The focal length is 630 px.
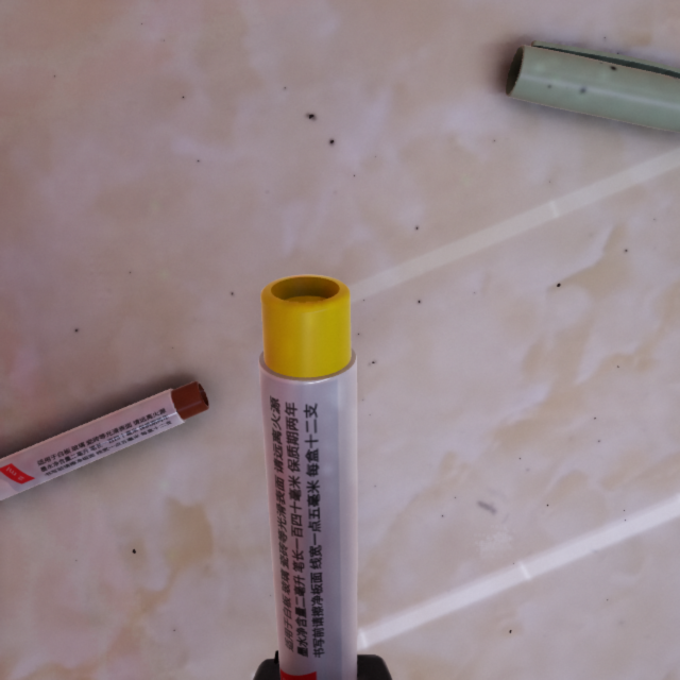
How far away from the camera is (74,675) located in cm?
18.3

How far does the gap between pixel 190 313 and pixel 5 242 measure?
0.053 meters

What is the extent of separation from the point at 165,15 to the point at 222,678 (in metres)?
0.187

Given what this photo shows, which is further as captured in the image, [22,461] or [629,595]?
[629,595]

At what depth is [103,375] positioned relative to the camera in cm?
17.7

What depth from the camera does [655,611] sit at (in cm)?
18.9

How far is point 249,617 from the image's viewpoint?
0.603 feet

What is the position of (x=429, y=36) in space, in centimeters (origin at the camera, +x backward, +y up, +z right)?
(-17.3, 8.3, 2.5)

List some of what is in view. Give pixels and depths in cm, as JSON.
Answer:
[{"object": "white pen", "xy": [312, 386], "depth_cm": 6.0}, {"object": "light green pen cap", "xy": [541, 81], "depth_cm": 16.3}]

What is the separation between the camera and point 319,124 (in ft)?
0.570

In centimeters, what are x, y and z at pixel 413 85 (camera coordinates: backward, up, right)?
(-17.4, 7.0, 2.0)

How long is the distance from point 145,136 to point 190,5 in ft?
0.121

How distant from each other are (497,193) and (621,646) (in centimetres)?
13.9

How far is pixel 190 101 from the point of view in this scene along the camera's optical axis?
0.564 feet

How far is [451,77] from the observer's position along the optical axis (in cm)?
17.4

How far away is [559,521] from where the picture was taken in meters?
0.185
